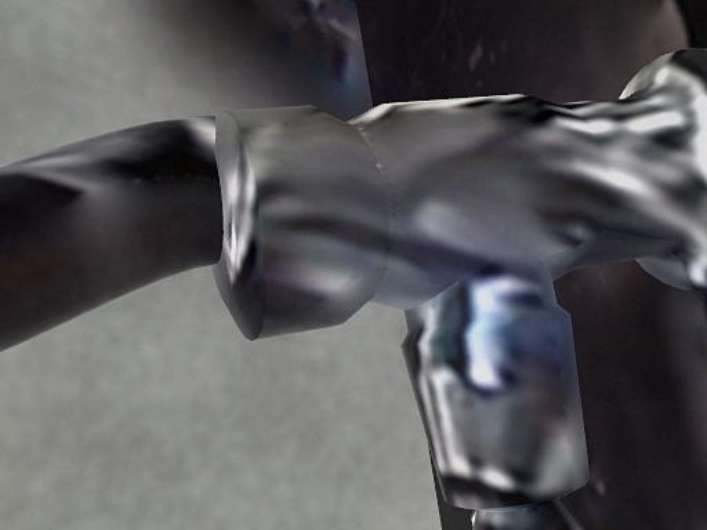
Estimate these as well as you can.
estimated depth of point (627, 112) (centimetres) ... 11.7
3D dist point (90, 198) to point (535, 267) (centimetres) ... 5.8
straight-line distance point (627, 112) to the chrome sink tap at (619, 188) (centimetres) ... 1.4
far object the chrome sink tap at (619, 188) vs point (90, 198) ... chrome sink tap at (619, 188)
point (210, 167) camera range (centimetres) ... 9.9
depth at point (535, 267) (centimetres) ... 10.8
